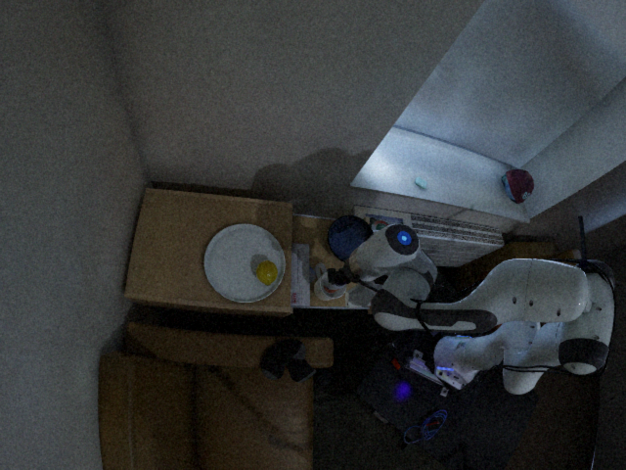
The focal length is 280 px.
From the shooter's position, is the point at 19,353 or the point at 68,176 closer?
the point at 19,353

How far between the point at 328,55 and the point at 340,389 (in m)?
1.64

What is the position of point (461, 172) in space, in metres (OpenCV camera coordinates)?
(0.778, -0.326, 1.330)

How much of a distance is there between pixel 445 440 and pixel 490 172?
4.667ft

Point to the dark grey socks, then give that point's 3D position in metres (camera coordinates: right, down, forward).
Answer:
(281,352), at (-0.099, 0.368, 0.831)

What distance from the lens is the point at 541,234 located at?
1655 mm

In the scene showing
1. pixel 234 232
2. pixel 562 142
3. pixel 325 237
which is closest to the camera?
pixel 234 232

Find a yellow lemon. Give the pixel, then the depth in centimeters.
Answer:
(270,276), 85.2 centimeters

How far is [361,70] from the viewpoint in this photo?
0.60 meters

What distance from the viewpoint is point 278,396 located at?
102.6 cm

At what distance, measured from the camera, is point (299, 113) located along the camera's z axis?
74.4 cm

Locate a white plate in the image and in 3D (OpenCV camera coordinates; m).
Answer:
(227,268), at (-0.273, 0.108, 0.875)

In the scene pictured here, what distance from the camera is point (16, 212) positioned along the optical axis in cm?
27.9

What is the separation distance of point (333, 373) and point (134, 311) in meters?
1.08

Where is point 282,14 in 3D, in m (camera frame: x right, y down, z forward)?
(-0.063, -0.454, 0.460)

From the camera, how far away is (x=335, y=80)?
0.64 meters

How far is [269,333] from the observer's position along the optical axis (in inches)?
60.37

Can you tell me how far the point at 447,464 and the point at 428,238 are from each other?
1056mm

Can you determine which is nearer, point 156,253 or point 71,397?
point 71,397

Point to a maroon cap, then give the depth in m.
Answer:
(522, 180), 1.255 m

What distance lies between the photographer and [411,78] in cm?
61.8
